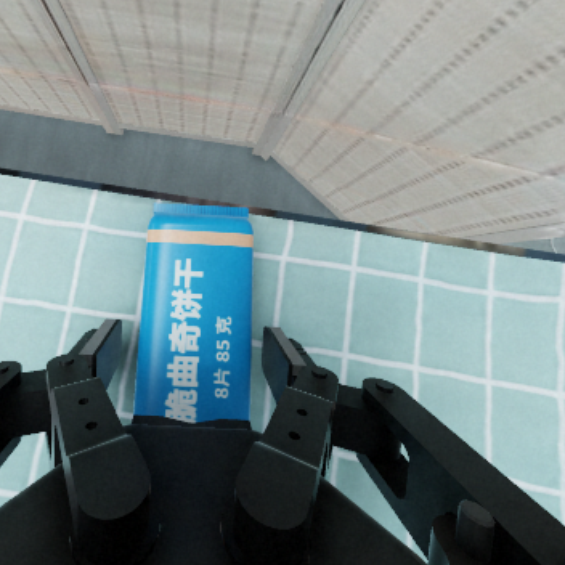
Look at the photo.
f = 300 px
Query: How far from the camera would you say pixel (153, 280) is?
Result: 12.8cm
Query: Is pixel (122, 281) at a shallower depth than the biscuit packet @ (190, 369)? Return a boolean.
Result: false
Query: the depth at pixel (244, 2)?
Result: 39.8cm
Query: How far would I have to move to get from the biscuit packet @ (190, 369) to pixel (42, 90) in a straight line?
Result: 91.5cm
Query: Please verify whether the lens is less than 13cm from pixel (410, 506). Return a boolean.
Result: true
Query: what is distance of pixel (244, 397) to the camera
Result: 14.4cm
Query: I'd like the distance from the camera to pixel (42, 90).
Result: 55.9cm
